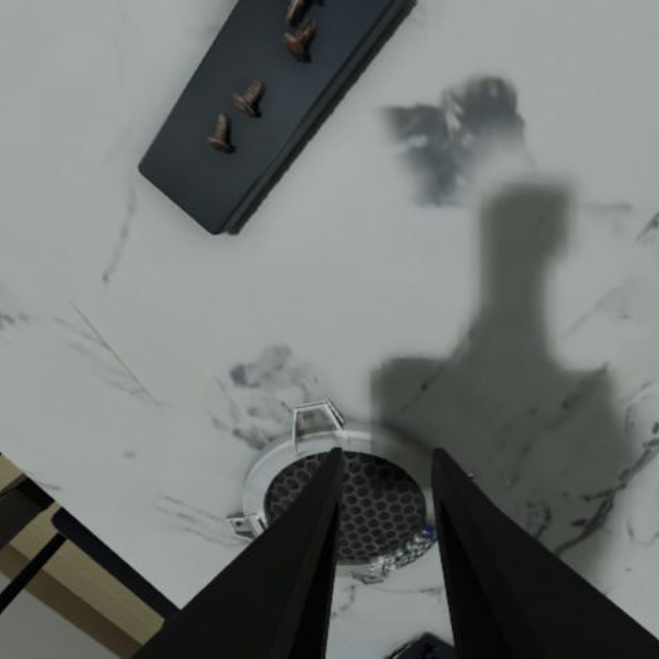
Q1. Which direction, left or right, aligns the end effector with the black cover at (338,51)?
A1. left

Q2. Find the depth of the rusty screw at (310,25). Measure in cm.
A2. 9.4

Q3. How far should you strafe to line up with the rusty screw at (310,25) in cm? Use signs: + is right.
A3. -2.3

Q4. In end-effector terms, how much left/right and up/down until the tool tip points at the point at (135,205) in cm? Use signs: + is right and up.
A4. -9.6, +7.5

